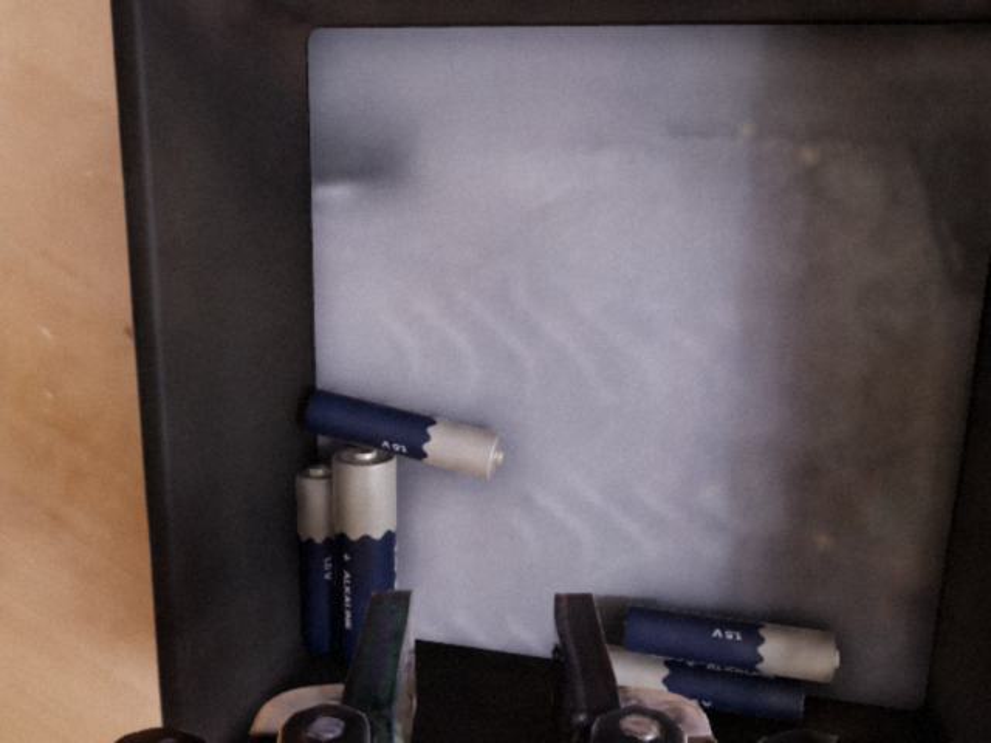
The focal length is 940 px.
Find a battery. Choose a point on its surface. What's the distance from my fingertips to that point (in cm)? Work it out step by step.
Where the fingertips would meet: pixel (484, 642), depth ≈ 16.3 cm
Battery: pixel (325, 421), depth ≈ 20.6 cm
Ahead = object depth - fingertip depth = 20.6 - 16.3 = 4.3 cm
Right of the fingertips ≈ -3.5 cm
Down from the fingertips ≈ -3.6 cm
Total distance = sqrt(ahead^2 + right^2 + down^2) = sqrt(4.3^2 + (-3.5)^2 + (-3.6)^2) = 6.6 cm
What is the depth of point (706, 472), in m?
0.20
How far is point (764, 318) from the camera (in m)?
0.19
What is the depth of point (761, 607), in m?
0.20
